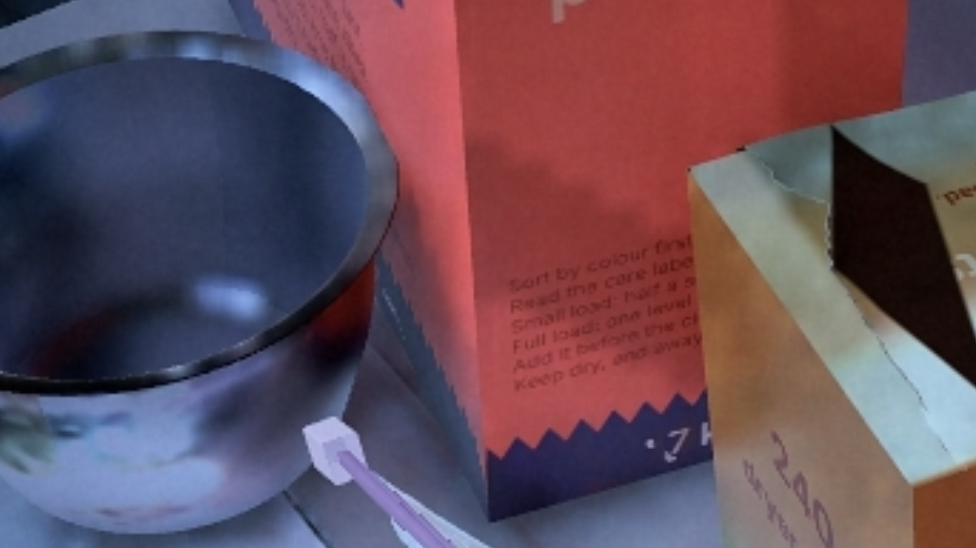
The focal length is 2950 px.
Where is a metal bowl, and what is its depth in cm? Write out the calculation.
Location: (132, 326)
Edges: (56, 516), (162, 31)
Size in pixels = √((162 - 56)² + (516 - 31)²) = 496 px
Physical size ≈ 12.4 cm
Depth = focal length · physical size / size in pixels = 2950 · 12.4 / 496 = 73.8 cm
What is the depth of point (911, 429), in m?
0.55
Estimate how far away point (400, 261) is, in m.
0.71
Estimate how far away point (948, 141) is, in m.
0.61
